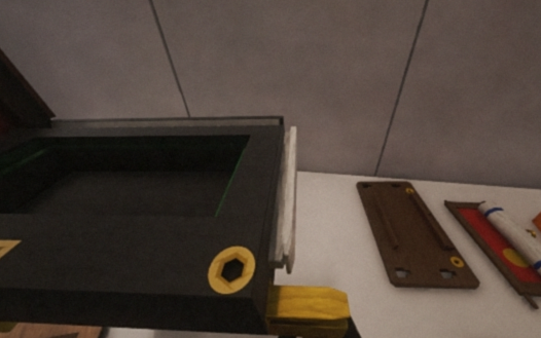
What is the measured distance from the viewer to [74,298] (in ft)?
0.192

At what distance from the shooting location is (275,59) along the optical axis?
320 mm

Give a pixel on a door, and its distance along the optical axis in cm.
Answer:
(530, 277), 21.8 cm

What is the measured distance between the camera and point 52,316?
7.2 cm

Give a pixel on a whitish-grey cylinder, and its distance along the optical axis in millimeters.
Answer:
(536, 252), 219 millimeters

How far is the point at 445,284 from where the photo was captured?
0.226 meters

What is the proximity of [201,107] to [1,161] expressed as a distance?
1.055ft

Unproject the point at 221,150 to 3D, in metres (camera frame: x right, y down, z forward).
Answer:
(-0.027, -0.012, 0.121)

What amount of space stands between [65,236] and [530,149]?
1.871 ft

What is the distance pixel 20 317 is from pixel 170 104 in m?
0.418

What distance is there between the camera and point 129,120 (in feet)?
0.468

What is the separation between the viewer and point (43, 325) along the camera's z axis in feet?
0.853

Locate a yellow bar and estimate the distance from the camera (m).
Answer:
(321, 303), 0.064 m

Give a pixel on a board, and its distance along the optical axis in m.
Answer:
(405, 248), 0.267 m

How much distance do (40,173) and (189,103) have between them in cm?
31.9

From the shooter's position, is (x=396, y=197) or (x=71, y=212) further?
(x=396, y=197)

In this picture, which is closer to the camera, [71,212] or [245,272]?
[245,272]

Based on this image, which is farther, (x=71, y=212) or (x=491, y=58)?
(x=491, y=58)

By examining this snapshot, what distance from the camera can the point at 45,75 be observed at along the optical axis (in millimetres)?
472

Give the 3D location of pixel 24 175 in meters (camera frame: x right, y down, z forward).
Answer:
(-0.136, 0.003, 0.126)

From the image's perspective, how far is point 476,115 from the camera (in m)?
0.286
